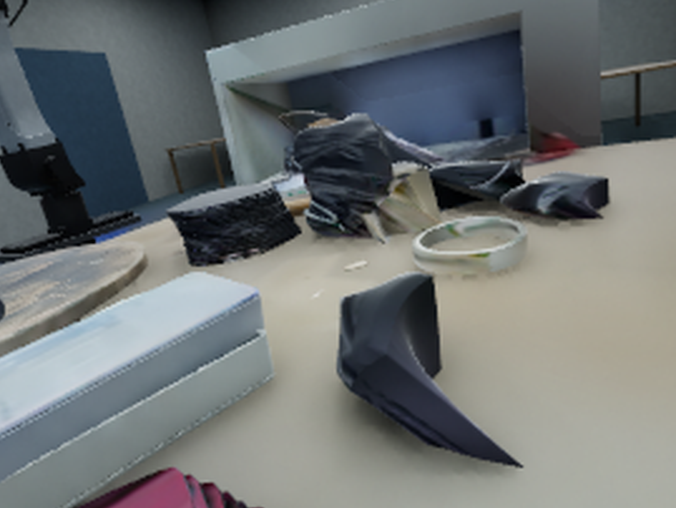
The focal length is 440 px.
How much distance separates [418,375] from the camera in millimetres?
153

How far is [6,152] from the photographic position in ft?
2.151

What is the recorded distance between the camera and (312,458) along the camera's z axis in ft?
0.560

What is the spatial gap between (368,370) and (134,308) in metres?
0.133

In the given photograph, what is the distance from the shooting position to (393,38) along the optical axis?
71.0 cm

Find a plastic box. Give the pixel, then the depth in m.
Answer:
(104, 408), 0.171 m

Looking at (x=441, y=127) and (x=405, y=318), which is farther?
(x=441, y=127)

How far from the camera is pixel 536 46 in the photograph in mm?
641

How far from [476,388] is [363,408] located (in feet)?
0.161

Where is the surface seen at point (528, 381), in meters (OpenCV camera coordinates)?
(0.081, 0.053, 0.190)

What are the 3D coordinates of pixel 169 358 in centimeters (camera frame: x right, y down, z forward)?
(-7.1, 4.3, 18.7)

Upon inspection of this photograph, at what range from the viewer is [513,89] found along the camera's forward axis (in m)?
0.930

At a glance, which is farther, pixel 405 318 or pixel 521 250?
pixel 521 250

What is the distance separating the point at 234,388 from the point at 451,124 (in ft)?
3.050

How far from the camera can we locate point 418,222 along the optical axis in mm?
411

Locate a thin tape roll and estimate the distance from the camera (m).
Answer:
[483, 227], 0.366 m

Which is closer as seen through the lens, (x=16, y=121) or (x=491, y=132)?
(x=16, y=121)

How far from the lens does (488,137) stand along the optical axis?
98.4 centimetres

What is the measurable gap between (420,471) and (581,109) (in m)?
0.669
